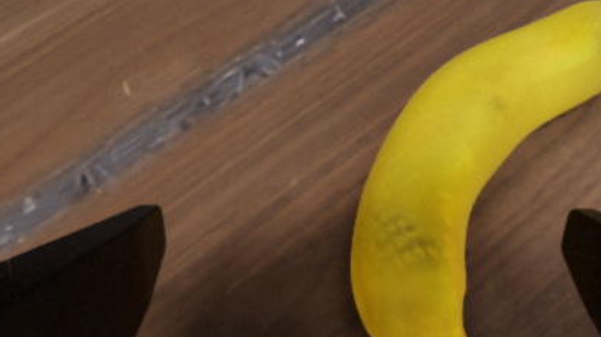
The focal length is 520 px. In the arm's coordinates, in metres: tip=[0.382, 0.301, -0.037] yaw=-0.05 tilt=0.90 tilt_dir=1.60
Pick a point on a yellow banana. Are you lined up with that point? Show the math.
Yellow banana: pixel (442, 116)
Going straight down, the gripper lands at: (367, 283)
Gap right in the image ≈ 0.025 m
Gap up in the image ≈ 0.051 m
Image right, in the arm's axes = (cos(yaw), sin(yaw)) = (cos(-0.05), sin(-0.05)) = (0.999, -0.050)
Image up, in the arm's axes = (-sin(yaw), cos(yaw)) = (0.050, 0.999)
Move = gap right · image right + gap up · image up = 0.025 · (0.999, -0.050) + 0.051 · (0.050, 0.999) = (0.028, 0.050) m
Target = tip + move = (0.382, 0.301) + (0.028, 0.050) = (0.410, 0.351) m
Length of the move = √(0.028² + 0.050²) = 0.057 m
Lined up (within 0.02 m)? 0.057 ≥ 0.02, so no
